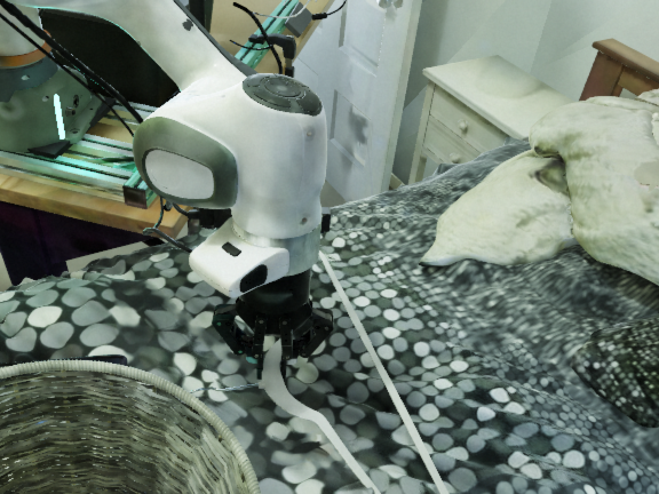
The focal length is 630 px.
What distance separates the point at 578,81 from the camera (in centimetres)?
162.9

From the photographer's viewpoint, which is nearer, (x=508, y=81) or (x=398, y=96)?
(x=508, y=81)

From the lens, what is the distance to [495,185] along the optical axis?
1.032 meters

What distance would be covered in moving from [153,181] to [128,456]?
0.806 feet

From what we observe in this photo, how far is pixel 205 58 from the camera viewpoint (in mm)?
640

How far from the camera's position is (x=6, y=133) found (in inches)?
40.51

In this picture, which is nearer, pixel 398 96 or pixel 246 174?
pixel 246 174

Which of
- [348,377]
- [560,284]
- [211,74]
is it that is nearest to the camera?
[211,74]

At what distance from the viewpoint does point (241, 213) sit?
23.12 inches

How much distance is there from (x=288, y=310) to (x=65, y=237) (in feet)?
2.087

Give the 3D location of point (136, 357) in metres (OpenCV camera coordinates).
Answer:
(-0.247, 0.141, 0.812)

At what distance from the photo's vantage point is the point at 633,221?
911 mm

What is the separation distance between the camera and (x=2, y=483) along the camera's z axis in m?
0.535

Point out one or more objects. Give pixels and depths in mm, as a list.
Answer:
- long pale strip (270, 377): 727 mm
- polka dot duvet (145, 280): 932 mm

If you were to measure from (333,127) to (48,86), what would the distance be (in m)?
1.423

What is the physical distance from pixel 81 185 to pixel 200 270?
1.780 ft

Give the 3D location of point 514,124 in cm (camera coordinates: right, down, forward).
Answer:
(44.8, -29.8, 153.3)

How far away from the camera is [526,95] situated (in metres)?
1.658
